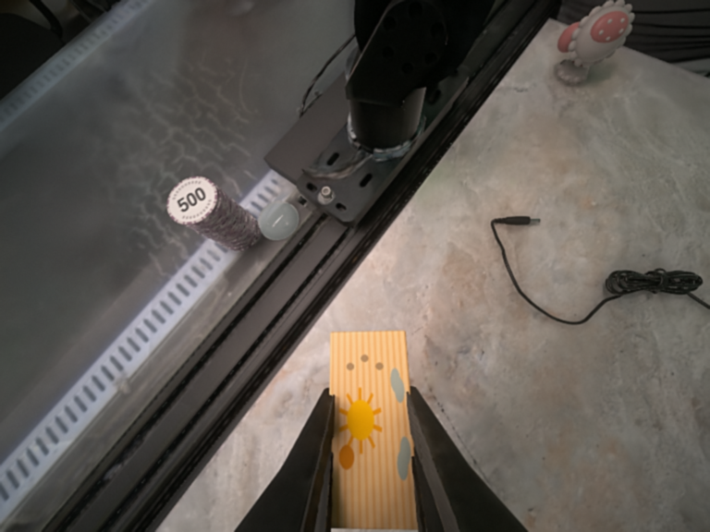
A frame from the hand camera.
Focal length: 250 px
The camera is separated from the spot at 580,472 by 18.4cm.
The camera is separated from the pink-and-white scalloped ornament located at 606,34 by 22.2cm.
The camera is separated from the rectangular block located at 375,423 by 8.3cm.
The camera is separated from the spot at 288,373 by 21.9cm.
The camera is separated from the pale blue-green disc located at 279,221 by 23.6cm.
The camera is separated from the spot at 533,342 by 20.8cm.
